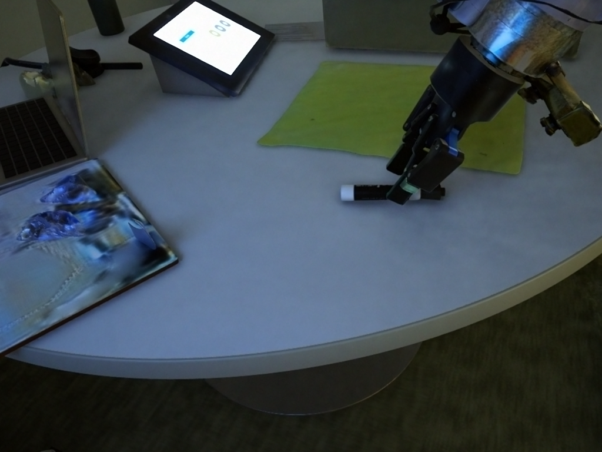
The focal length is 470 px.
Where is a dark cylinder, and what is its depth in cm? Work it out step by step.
Pixel: (115, 25)
Edge pixels: (94, 19), (119, 11)
Size in the image = √((119 − 94)² + (19 − 11)²) = 26 px
Real size ≈ 6.5 cm
Distance from the camera = focal length × real size ÷ size in the image = 470 × 6.5 ÷ 26 = 117.5 cm
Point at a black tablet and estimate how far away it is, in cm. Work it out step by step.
Pixel: (212, 35)
Edge pixels: (145, 24), (247, 78)
Size in the image = √((247 − 145)² + (78 − 24)²) = 115 px
Real size ≈ 20.6 cm
Distance from the camera = focal length × real size ÷ size in the image = 470 × 20.6 ÷ 115 = 84.2 cm
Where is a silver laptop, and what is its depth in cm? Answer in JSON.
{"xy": [25, 136], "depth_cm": 76.9}
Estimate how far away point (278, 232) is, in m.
0.530
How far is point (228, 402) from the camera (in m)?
1.166
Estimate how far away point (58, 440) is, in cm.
113.7
